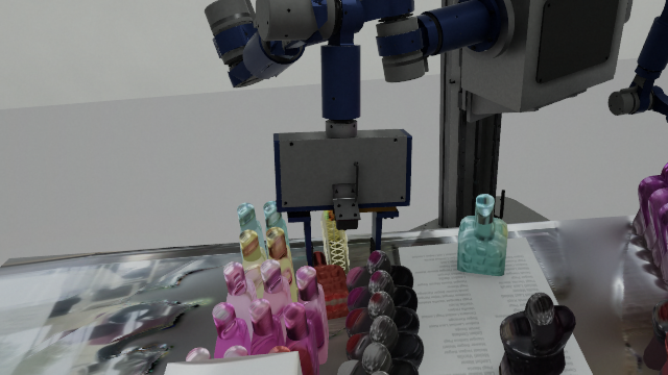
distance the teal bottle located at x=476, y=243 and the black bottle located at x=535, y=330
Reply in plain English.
The real-world distance between the teal bottle located at x=476, y=243 and the black bottle located at x=535, y=330 is approximately 0.179m.
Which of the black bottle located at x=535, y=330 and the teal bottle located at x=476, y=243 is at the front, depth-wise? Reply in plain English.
Between the teal bottle located at x=476, y=243 and the black bottle located at x=535, y=330, the nearer to the camera turns out to be the black bottle.
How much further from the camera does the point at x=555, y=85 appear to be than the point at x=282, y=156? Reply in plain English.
Depth-wise, the point at x=555, y=85 exceeds the point at x=282, y=156 by 0.538m.
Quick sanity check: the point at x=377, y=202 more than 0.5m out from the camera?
yes
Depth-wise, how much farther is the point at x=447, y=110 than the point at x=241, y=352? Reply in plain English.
Depth-wise, the point at x=447, y=110 exceeds the point at x=241, y=352 by 1.009m.
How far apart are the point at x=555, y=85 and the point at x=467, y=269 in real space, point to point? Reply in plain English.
The segment joining the point at x=555, y=85 and the point at x=467, y=269 has a length of 0.599m.
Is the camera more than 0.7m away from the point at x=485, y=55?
yes
